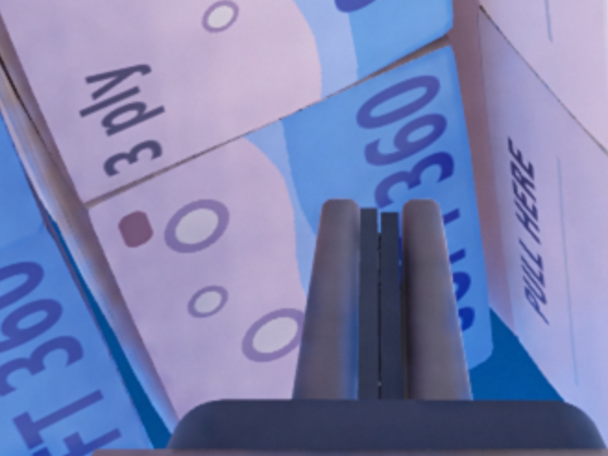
Say the depth of pixel (533,250). Give it in m. Digits only.

0.402

Checking: how far is pixel (180,146) from my camera right now? Give it in m. Digits only.

0.345

From the camera, how far is pixel (571,372)? Give it in m. Digits only.

0.421

